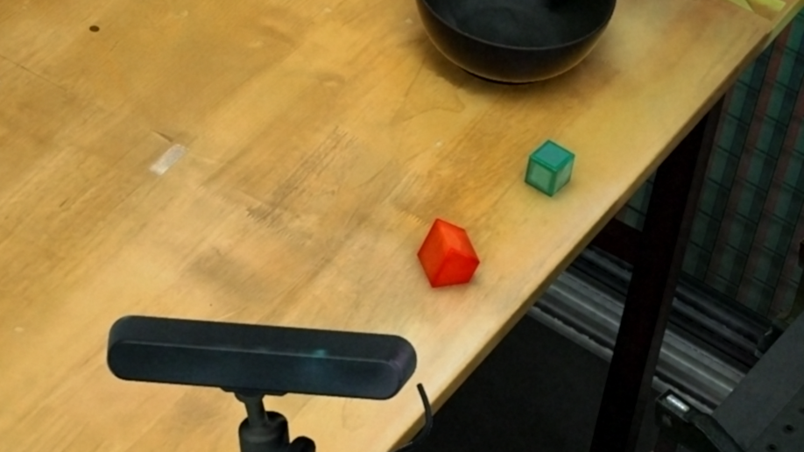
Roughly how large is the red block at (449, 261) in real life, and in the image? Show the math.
Actual size: about 5.1 cm
Edges: (432, 223), (460, 284)
Size in the image = sqrt((460 - 432)^2 + (284 - 223)^2) = 67 px
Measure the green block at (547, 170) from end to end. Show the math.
Actual size: about 4.0 cm
Edges: (537, 190), (562, 146)
Size in the image = sqrt((562 - 537)^2 + (190 - 146)^2) = 51 px
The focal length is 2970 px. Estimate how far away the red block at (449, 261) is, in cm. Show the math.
Distance from the camera = focal length * actual size / size in the image = 2970 * 5.1 / 67 = 226.1 cm
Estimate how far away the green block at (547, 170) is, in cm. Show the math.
Distance from the camera = focal length * actual size / size in the image = 2970 * 4.0 / 51 = 232.9 cm
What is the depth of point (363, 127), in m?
2.42
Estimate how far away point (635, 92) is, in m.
2.49
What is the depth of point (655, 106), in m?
2.48
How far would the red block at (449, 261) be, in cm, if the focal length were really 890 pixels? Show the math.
Distance from the camera = focal length * actual size / size in the image = 890 * 5.1 / 67 = 67.7 cm
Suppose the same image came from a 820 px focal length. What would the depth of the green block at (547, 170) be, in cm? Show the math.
Distance from the camera = focal length * actual size / size in the image = 820 * 4.0 / 51 = 64.3 cm
